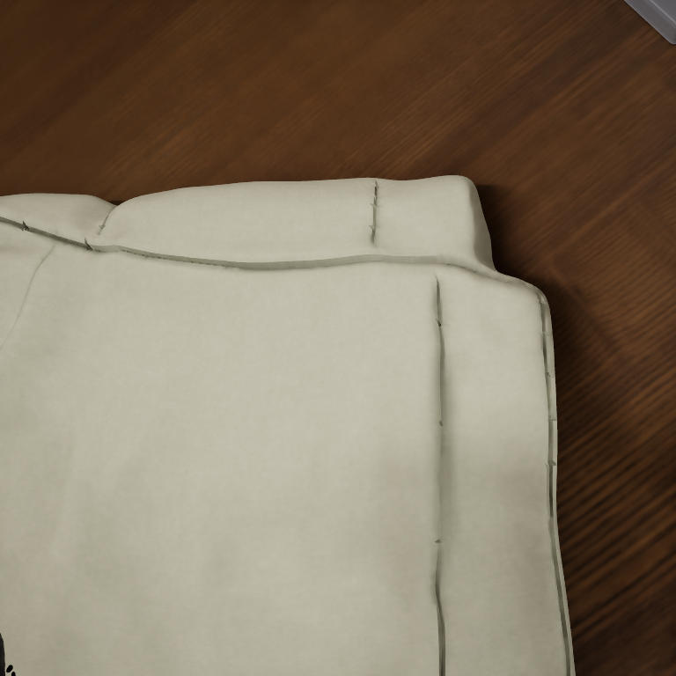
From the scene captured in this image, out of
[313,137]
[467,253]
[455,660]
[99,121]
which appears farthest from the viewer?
[99,121]

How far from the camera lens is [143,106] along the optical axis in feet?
0.905

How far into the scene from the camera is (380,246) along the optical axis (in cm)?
20.4

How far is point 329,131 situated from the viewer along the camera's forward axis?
254mm

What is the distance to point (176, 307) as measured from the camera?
0.217 meters

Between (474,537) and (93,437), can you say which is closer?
(474,537)

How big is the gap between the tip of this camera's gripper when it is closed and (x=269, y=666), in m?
0.097

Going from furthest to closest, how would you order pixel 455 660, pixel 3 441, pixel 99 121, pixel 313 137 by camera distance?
pixel 99 121
pixel 313 137
pixel 3 441
pixel 455 660

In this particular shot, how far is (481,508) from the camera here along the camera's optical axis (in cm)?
18.1

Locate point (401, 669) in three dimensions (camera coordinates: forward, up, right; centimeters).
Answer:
(17.0, -8.6, 1.7)

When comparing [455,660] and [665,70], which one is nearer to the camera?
[455,660]

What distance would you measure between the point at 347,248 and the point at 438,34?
0.108 m

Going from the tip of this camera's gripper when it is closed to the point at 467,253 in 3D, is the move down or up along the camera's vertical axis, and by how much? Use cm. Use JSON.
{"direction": "up", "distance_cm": 7.3}

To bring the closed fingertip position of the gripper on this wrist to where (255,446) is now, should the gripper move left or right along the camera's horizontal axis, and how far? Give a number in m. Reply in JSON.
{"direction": "left", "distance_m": 0.024}

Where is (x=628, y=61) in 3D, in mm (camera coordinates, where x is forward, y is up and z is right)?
(234, 99, 104)

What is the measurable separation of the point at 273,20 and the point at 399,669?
243 mm

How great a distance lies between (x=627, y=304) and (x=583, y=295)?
0.046 ft

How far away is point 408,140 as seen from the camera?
0.808ft

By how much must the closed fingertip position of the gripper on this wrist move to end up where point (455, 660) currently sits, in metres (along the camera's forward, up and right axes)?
(0.079, -0.036, 0.030)

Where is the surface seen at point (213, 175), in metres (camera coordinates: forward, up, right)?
(0.262, 0.065, -0.050)

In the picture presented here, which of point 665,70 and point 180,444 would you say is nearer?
point 180,444

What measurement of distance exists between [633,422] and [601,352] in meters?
0.024

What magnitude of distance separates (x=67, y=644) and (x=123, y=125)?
0.199m

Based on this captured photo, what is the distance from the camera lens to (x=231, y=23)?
275 millimetres

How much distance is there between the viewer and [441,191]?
0.208 meters

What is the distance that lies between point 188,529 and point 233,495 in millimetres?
17

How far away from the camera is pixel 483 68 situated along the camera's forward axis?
246 millimetres
